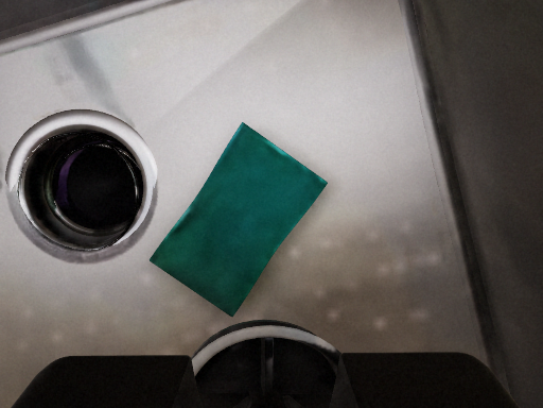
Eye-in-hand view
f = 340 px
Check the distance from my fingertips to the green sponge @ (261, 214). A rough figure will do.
11 cm.
